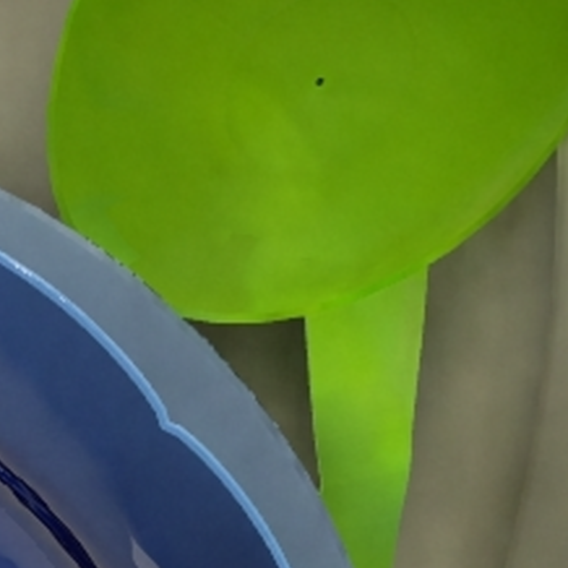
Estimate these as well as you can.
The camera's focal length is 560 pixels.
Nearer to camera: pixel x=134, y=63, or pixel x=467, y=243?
pixel x=134, y=63
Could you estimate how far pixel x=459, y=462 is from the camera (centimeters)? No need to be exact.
13
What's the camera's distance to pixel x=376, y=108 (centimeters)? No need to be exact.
12
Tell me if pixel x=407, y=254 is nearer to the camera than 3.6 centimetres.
No
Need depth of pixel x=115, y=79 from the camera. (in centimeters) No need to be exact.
10
